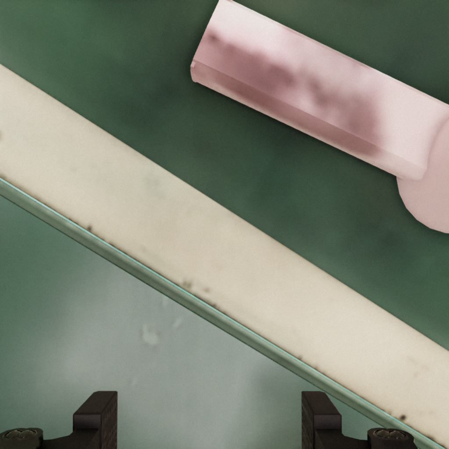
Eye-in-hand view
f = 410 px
lateral offset of the fan housing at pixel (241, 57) from the gripper fingers, in inches? Tell me briefly.
0.5 inches to the right, roughly.

Q: how far are the fingertips from point (5, 329), in inches? Tell me briefly.
Around 4.7 inches, I'd say.

How much up or down, in gripper terms, separates the jaws' aim from the fan housing, in inches? Tell me briefly.
Should be 5.2 inches up.

how far is the fan housing in front of gripper along the direction its pointing
(Unit: inches) Tell me briefly.
Close to 1.6 inches.

Sideways and up-down adjustment to point the claw at point (416, 192), in inches? Answer in a sentence.
Move the gripper 3.6 inches to the right and 3.0 inches up.

